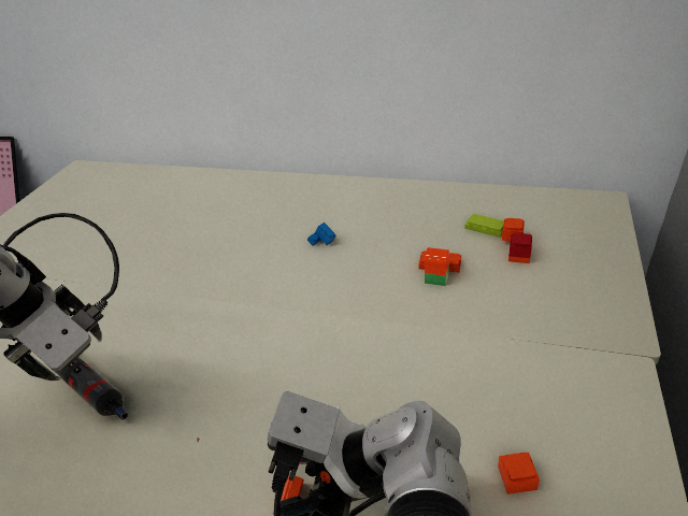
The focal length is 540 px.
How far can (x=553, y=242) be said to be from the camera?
85.5 centimetres

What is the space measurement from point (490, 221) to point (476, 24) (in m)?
0.313

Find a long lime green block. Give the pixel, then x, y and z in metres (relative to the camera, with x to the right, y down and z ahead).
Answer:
(479,220), at (0.226, -0.062, 0.896)

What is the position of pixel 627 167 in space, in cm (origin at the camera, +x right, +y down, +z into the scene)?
(48.4, -15.5, 92.1)

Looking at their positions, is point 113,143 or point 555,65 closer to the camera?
point 555,65

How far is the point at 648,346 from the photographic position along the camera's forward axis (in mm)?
676

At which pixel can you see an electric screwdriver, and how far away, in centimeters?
(97, 397), 66.2 centimeters

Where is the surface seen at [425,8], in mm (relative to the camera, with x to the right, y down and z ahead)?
(129, -396, 854)

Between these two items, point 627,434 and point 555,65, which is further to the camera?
point 555,65

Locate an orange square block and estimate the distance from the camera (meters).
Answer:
(514, 471), 0.540 meters

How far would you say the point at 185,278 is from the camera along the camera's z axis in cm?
87.9

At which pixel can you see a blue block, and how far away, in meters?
[328,234], 0.892 meters

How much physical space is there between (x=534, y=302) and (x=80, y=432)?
61.8 cm

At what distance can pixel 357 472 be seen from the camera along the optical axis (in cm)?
46.1

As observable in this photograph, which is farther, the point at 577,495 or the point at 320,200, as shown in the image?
the point at 320,200

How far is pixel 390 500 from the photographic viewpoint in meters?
0.370

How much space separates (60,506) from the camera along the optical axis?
0.588 meters

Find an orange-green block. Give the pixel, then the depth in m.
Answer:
[432, 257], 0.780 m

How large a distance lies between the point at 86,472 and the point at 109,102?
812mm

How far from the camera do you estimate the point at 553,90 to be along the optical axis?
877 millimetres

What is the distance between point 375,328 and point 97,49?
812mm

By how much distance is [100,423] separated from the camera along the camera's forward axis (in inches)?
26.41
